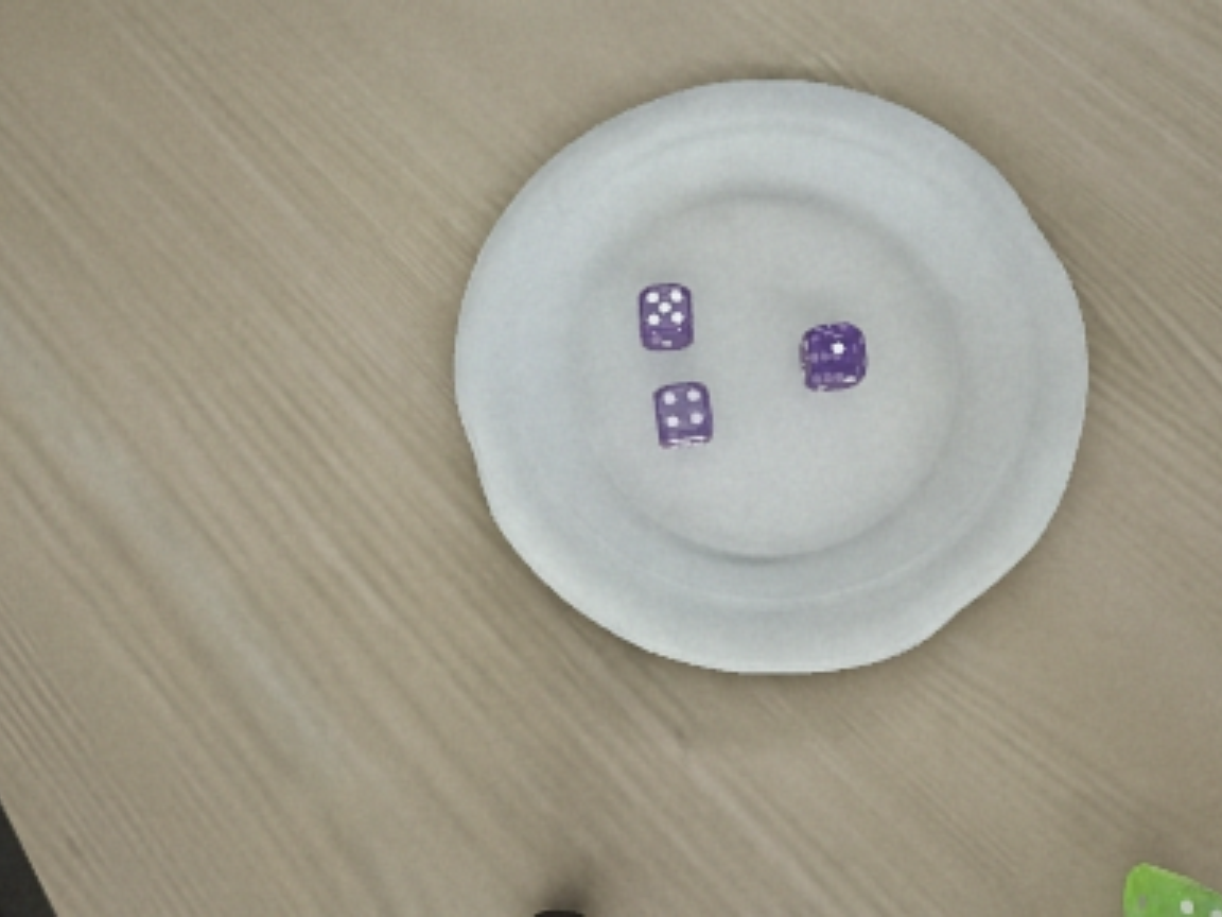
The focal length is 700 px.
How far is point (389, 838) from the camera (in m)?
0.172
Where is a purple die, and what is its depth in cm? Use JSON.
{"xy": [673, 316], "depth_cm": 17.8}
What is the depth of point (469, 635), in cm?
18.1
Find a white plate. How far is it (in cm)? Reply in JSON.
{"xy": [552, 437], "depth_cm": 18.2}
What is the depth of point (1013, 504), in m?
0.165
